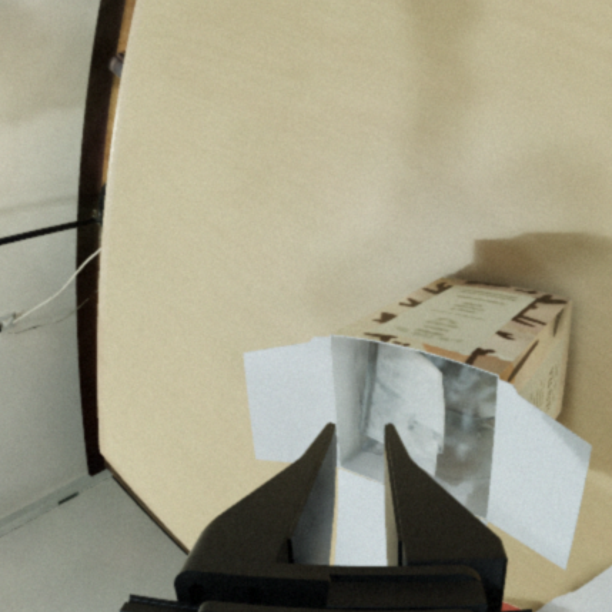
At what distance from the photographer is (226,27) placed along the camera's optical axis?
38.0 cm

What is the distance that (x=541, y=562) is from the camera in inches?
12.94

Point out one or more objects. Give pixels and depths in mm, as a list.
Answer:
- open box [467,330]: 235 mm

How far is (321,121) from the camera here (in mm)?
347

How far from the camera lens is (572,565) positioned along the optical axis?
31.3 centimetres

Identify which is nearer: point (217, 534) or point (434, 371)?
point (217, 534)

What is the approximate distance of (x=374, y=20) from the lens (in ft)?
0.99

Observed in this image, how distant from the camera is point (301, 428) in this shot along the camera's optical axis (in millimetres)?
266

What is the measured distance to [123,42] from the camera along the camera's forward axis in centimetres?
172.9

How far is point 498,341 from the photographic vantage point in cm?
22.3

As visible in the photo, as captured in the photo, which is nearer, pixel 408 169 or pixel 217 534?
pixel 217 534

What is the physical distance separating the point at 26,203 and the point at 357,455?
6.249ft

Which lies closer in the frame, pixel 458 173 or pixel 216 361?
pixel 458 173

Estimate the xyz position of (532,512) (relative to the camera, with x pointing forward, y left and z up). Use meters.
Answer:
(0.193, -0.085, -0.080)

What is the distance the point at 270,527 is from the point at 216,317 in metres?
0.37

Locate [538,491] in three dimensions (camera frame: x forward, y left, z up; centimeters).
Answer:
(18.8, -8.5, -7.0)

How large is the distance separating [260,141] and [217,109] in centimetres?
5.3

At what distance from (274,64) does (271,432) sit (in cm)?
24.3
